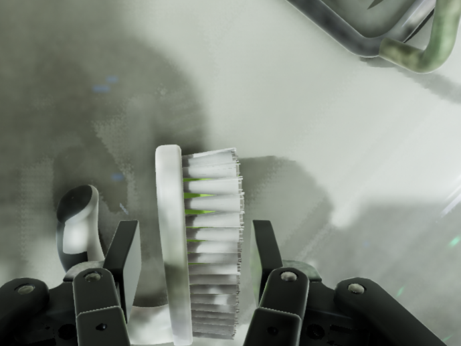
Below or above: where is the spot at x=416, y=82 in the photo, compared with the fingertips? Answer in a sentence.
In the photo, the spot at x=416, y=82 is above the fingertips.
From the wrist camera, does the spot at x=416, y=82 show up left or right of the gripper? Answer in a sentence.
Aligning the TCP with the spot at x=416, y=82 requires a shift to the right.
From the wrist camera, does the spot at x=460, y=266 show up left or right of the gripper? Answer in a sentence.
Aligning the TCP with the spot at x=460, y=266 requires a shift to the right.
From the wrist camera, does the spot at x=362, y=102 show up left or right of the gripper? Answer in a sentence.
Aligning the TCP with the spot at x=362, y=102 requires a shift to the right.
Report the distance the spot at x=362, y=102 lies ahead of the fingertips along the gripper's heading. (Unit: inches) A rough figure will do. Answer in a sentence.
To be level with the spot at x=362, y=102, the gripper must still advance 1in.
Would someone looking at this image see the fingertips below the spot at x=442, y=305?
Nope.
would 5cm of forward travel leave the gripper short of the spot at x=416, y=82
nope
